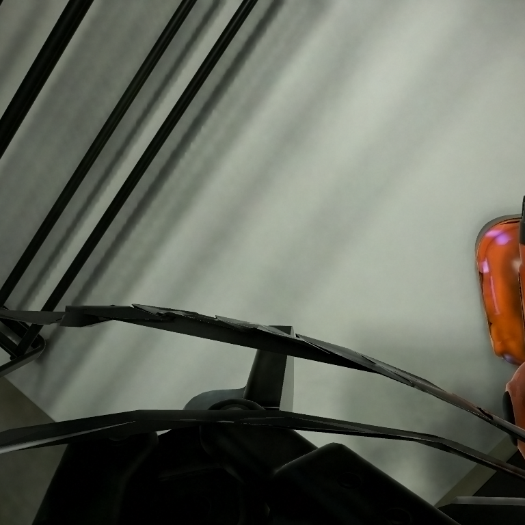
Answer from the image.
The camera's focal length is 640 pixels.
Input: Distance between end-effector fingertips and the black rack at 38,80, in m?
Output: roughly 0.259 metres
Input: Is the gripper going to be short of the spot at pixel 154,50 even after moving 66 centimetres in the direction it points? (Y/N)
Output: N
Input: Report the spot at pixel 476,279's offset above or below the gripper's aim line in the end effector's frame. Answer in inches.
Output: 4.6 inches down
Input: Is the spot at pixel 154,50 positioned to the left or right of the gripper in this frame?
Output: left
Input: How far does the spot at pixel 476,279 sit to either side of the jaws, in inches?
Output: 3.5 inches to the right
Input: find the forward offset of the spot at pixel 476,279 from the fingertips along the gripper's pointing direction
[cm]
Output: roughly 36.0 centimetres
